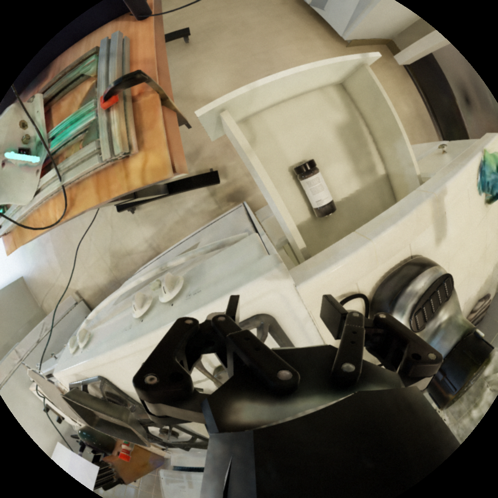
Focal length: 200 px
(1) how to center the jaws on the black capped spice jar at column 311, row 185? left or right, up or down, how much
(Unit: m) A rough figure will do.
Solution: 0.08 to the right / 0.13 up
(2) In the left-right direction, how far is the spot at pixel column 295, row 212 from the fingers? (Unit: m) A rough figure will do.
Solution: 0.06 to the right
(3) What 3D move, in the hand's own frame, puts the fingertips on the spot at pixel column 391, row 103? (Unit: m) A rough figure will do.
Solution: 0.24 to the right / 0.30 up / 0.13 forward
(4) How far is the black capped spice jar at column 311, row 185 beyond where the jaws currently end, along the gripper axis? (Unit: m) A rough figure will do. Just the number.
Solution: 0.20
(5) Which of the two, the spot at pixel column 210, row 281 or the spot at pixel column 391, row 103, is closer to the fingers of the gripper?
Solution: spot at pixel column 210, row 281
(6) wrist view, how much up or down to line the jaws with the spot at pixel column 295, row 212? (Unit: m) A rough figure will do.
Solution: 0.08 up
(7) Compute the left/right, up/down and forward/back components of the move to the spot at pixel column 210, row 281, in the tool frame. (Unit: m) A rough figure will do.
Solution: 0.08 to the left / 0.02 down / 0.12 forward
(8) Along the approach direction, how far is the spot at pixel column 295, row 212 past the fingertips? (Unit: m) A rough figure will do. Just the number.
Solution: 0.24
